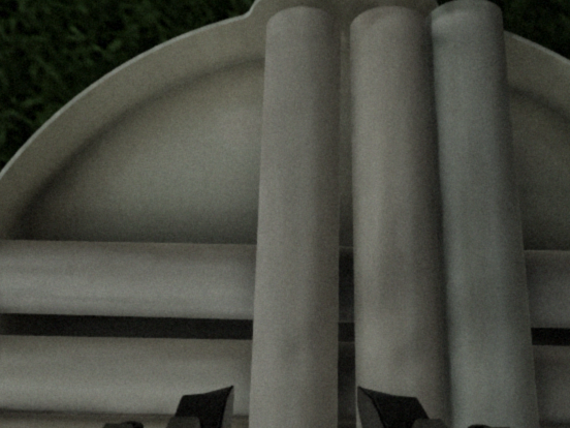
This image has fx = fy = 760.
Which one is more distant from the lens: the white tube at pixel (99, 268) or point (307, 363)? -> the white tube at pixel (99, 268)
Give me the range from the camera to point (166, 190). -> ~33.2 cm
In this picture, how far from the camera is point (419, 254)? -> ~25.9 cm
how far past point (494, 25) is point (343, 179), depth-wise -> ~4.4 cm
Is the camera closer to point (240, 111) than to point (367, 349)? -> no
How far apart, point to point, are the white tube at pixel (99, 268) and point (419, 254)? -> ~12.1 cm
